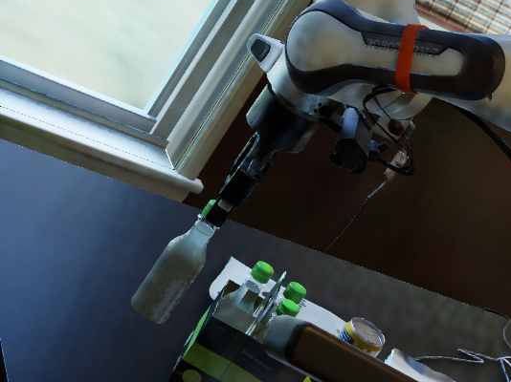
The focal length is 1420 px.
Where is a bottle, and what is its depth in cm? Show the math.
Location: (183, 271)
Edge pixels: (159, 256), (194, 279)
Apparent size = √((194 - 159)² + (279 - 256)²) = 42 px
Physical size ≈ 4.9 cm
Depth = focal length × physical size / apparent size = 1420 × 4.9 / 42 = 165.7 cm
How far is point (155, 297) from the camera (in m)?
1.672
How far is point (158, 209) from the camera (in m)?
2.169
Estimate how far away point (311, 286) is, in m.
2.248
